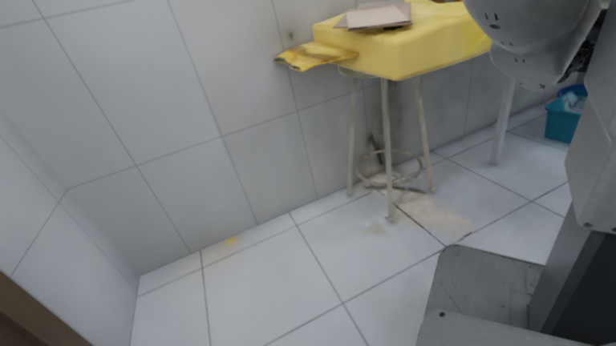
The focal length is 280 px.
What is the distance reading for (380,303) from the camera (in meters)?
0.93

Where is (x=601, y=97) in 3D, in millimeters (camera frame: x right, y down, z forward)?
(313, -81, 296)

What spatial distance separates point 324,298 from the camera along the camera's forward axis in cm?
98.5

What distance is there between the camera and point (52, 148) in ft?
3.00

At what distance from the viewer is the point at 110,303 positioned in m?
0.96

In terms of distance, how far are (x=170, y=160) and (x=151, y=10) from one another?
0.51 m

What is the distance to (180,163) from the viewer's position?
109.6 centimetres

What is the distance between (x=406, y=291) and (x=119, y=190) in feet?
3.62

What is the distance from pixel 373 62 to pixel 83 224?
112.0cm

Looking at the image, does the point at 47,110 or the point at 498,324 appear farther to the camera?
the point at 47,110

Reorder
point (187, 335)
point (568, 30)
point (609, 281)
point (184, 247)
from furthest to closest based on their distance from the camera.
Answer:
point (184, 247)
point (187, 335)
point (609, 281)
point (568, 30)

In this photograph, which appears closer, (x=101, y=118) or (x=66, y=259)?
(x=66, y=259)

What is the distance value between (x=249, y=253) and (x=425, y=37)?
104.1cm

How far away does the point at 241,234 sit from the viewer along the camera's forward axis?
4.426 feet

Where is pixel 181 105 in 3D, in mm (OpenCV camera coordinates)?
(-457, -245, 1006)

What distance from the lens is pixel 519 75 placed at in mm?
434

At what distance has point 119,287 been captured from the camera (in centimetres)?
105.9
